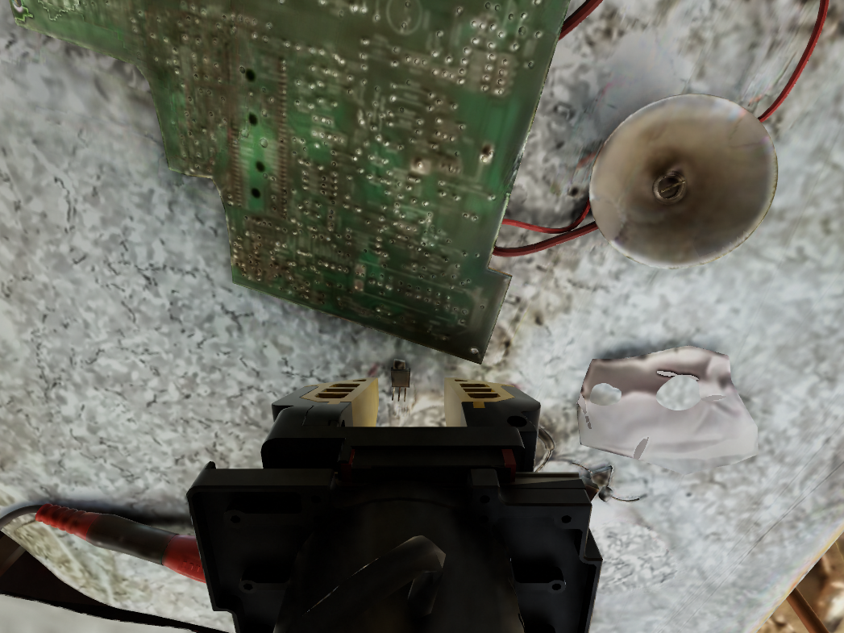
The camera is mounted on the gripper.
How far left/right must the TCP travel to sit in line with the crumpled scrap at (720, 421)?
Answer:
Seen from the wrist camera, the crumpled scrap is offset from the fingertips by 0.153 m right.
Give the lateral move that would center the gripper on the spot at (88, 254).
Answer:
The TCP must translate sideways to align with the spot at (88, 254), by 0.139 m left.
Tell me whether the spot at (621, 568) is left or right of the end effector.
Answer:
To center on the spot at (621, 568), the arm must translate right.
Vertical misalignment, gripper frame, to the crumpled scrap: how much and which way?
Answer:
On the wrist cam picture, the crumpled scrap is away from where the fingers aim, vertically, by 0.022 m down.
